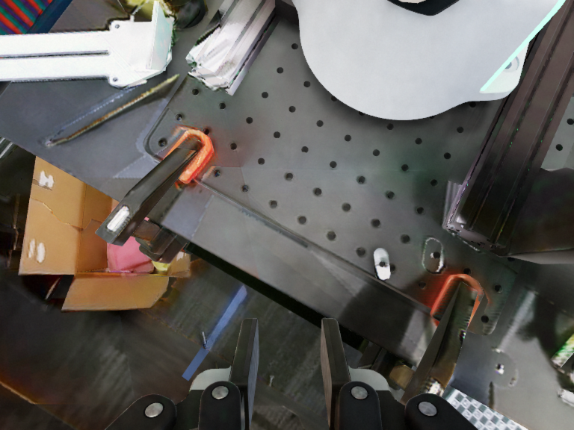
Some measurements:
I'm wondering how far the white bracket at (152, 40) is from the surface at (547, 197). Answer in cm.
30.6 centimetres
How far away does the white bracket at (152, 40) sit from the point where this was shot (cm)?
28.0 centimetres
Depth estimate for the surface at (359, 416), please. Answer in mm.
102 millimetres
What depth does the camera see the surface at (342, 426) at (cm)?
10.0 centimetres
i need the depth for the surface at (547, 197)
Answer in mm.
243 millimetres
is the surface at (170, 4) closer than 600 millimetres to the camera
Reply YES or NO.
YES
